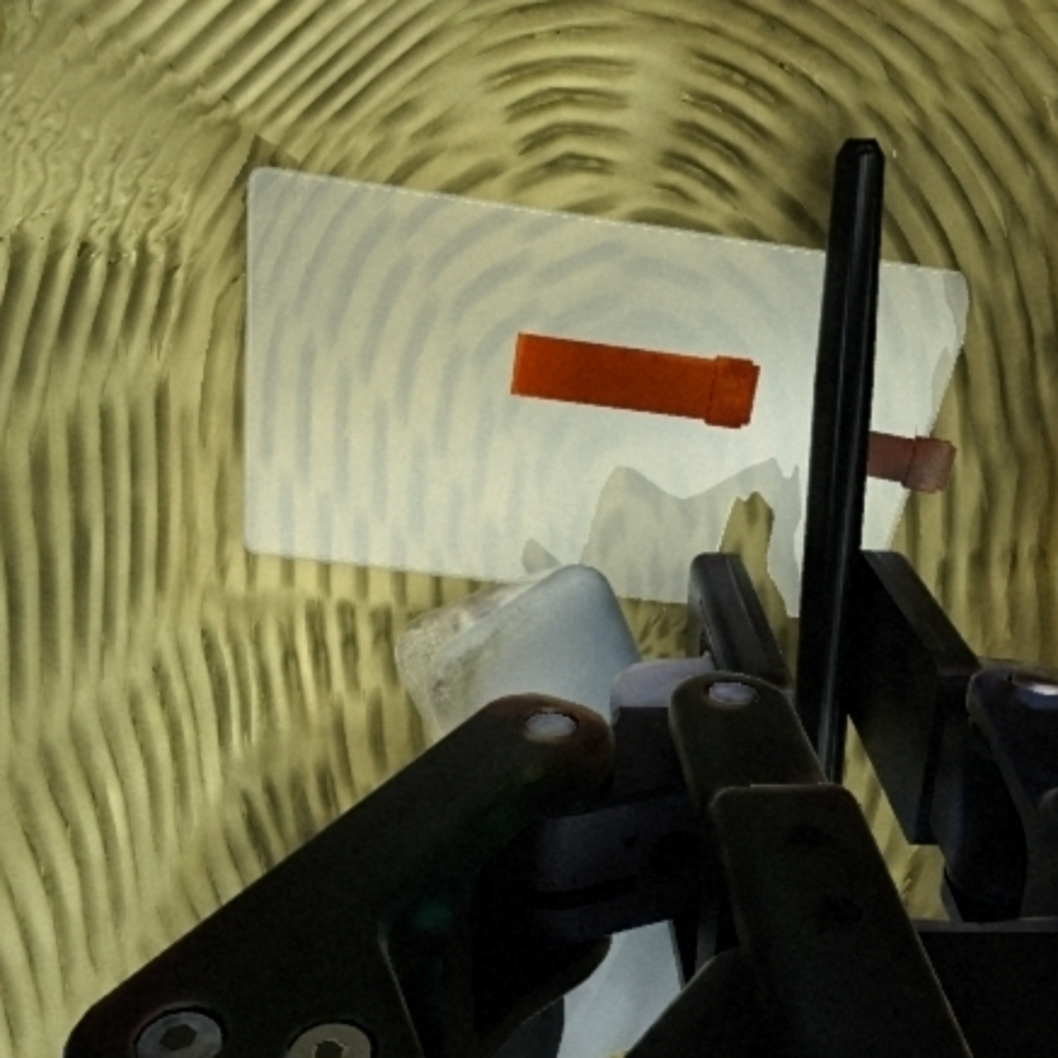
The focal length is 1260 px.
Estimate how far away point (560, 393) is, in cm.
16.0
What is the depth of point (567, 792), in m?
0.113
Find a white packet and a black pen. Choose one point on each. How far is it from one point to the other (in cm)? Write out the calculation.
White packet: pixel (374, 381), depth ≈ 15.9 cm
Black pen: pixel (841, 529), depth ≈ 15.9 cm
Offset across the image ≈ 6.2 cm
Depth offset = 15.9 - 15.9 = 0.0 cm
Straight-line distance = √(offset across the image² + depth offset²) = √(6.2² + 0.0²) = 6.2 cm
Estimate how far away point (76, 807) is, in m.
0.151
